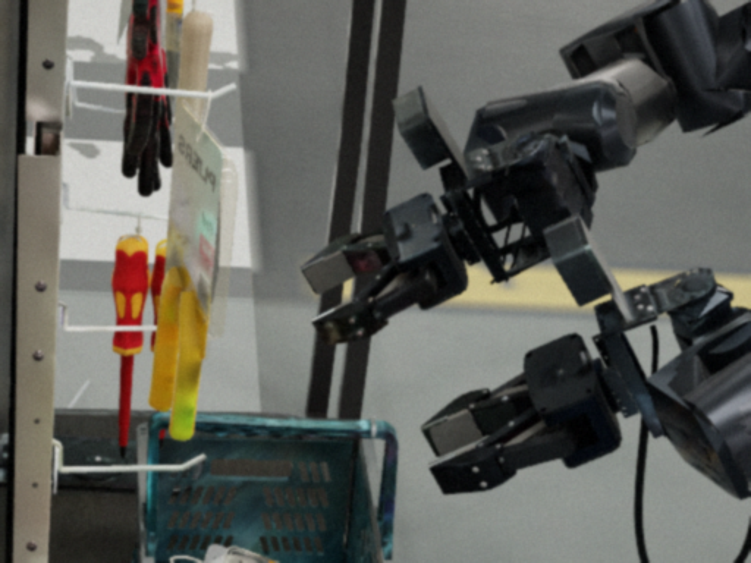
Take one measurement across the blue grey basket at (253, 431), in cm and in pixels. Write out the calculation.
Actual size ≈ 22.2 cm
Edges: (135, 486), (396, 493)
Size in the image = √((396 − 135)² + (493 − 486)²) = 261 px
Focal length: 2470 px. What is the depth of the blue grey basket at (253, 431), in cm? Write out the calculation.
Distance from the camera = focal length × actual size / size in the image = 2470 × 22.2 / 261 = 210.1 cm
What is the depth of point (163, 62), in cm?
190.3
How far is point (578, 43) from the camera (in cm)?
223.3
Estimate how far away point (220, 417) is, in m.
1.941
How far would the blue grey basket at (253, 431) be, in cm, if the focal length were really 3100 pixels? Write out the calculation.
Distance from the camera = focal length × actual size / size in the image = 3100 × 22.2 / 261 = 263.7 cm
